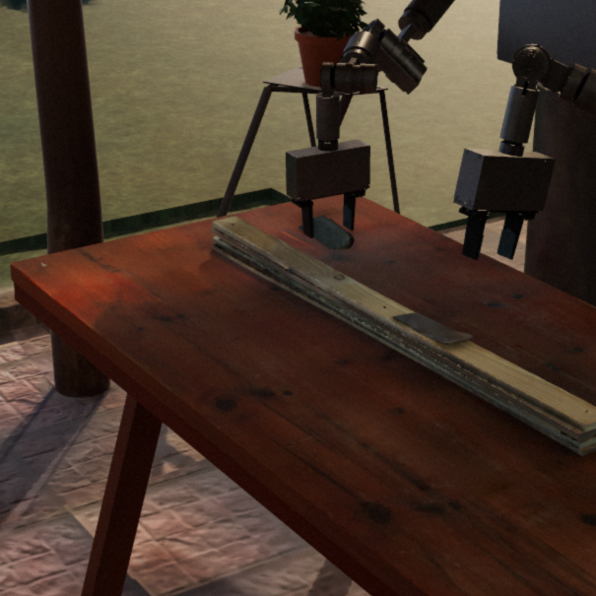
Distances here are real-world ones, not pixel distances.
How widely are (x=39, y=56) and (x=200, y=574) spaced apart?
50.15 inches

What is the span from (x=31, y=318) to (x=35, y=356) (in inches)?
8.30

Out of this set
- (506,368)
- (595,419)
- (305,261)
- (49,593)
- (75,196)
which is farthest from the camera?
(75,196)

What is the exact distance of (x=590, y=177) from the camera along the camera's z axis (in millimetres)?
2730

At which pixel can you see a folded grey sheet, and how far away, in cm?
[322,224], 276.1 cm

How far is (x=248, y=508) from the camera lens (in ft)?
10.847

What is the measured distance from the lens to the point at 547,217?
2780mm

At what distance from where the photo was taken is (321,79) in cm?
259.7

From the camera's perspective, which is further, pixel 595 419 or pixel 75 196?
pixel 75 196

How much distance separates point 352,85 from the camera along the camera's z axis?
2.595 meters

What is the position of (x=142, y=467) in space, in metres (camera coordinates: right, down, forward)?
(-0.293, 0.319, 2.776)

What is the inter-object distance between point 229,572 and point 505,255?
112.8 cm

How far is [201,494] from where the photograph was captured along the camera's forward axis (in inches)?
132.38

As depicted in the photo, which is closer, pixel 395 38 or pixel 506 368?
pixel 506 368

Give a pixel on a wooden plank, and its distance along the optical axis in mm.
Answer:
(226, 253), 2649 mm

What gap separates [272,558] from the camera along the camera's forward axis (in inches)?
122.97

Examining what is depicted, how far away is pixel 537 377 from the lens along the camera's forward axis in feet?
6.913

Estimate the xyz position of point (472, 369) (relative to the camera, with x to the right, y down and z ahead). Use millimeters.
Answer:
(253, 104, 2145)

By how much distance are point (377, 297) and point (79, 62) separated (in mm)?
1395
